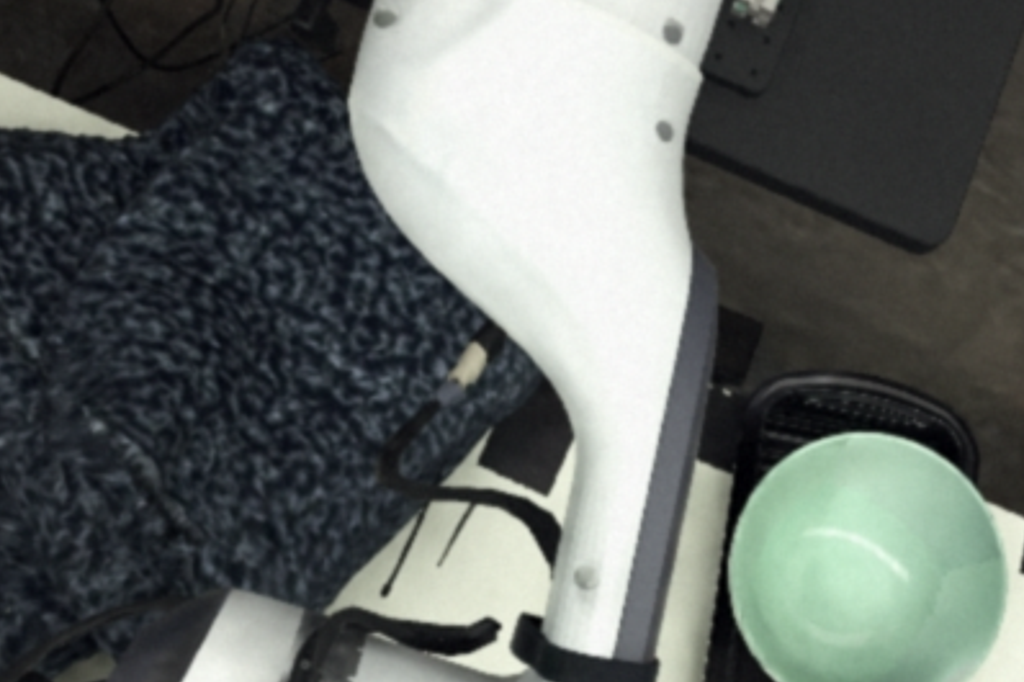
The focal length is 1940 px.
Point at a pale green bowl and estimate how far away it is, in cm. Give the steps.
Position in the image: (858, 606)
Endpoints: (766, 476), (969, 679)
Size in pixels = sqrt((969 - 766)^2 + (679 - 476)^2) = 287 px
True size ≈ 16.7 cm
Distance from the camera = focal length * true size / size in pixels = 1940 * 16.7 / 287 = 112.9 cm
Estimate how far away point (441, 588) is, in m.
1.137
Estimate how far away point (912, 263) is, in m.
2.100
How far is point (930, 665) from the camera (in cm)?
116.1
